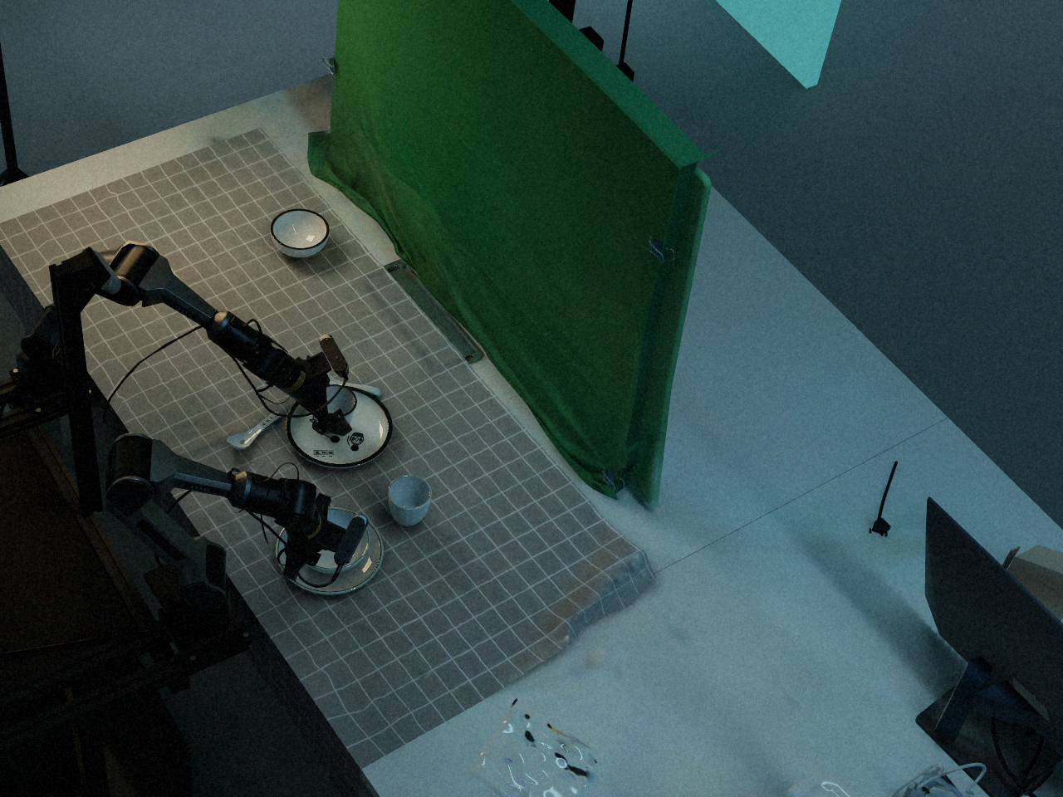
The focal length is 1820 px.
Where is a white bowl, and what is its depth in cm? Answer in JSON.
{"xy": [311, 236], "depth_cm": 356.1}
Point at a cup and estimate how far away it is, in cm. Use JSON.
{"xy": [404, 492], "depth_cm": 315.1}
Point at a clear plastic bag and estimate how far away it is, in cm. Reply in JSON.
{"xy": [555, 760], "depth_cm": 287.9}
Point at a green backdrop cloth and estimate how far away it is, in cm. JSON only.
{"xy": [450, 144], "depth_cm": 324.5}
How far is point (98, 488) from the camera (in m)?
3.10
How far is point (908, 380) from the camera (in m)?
3.50
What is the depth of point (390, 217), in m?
3.58
